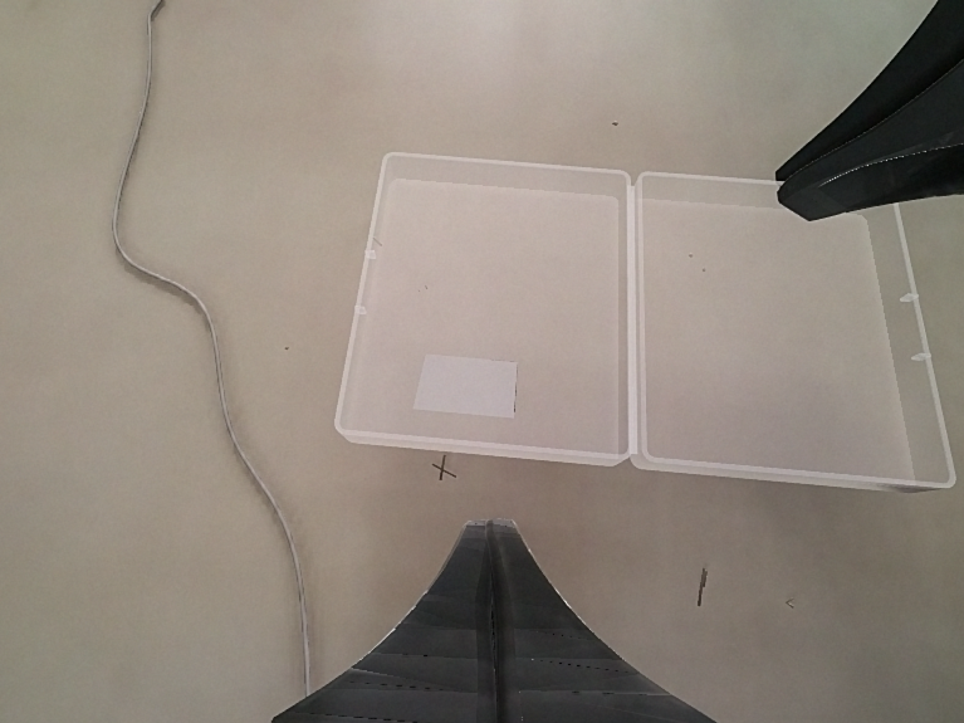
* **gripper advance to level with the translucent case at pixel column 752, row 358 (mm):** 79
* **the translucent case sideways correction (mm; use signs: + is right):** +93
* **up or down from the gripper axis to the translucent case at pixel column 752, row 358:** up
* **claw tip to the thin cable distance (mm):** 156
